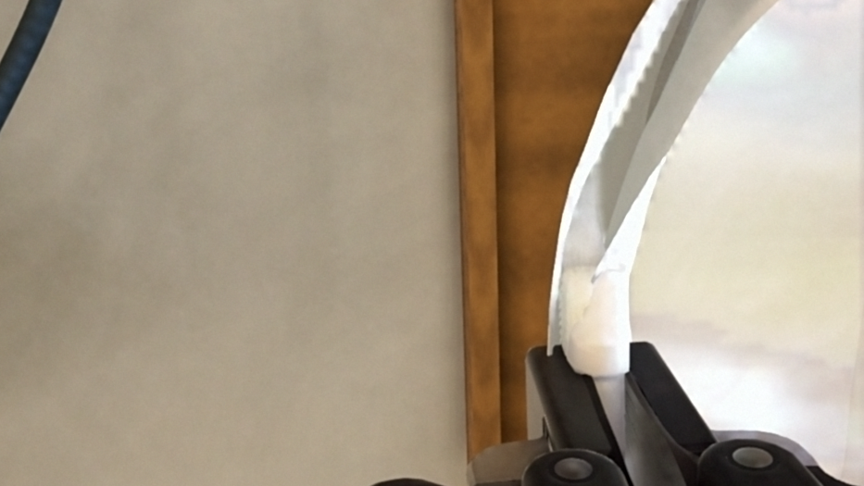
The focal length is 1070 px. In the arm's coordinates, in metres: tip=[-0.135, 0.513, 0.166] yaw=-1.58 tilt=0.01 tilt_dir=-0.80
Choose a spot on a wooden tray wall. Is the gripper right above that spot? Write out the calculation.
Wooden tray wall: pixel (478, 235)
Going straight down, the gripper lands at: (491, 207)
Offset right in the image: about -0.004 m
Offset up in the image: about -0.008 m
Image right, in the arm's axes = (cos(yaw), sin(yaw)) = (cos(-1.58), sin(-1.58)) = (-0.009, -1.000)
Image up, in the arm's axes = (-sin(yaw), cos(yaw)) = (1.000, -0.009)
Move = offset right * image right + offset up * image up = -0.004 * (-0.009, -1.000) + (-0.008) * (1.000, -0.009) = (-0.008, 0.004) m
New position = tip + move = (-0.135, 0.513) + (-0.008, 0.004) = (-0.143, 0.517) m
Length of the move = sqrt((-0.008)^2 + 0.004^2) = 0.009 m
Lined up (within 0.02 m)? 0.009 < 0.02, so yes
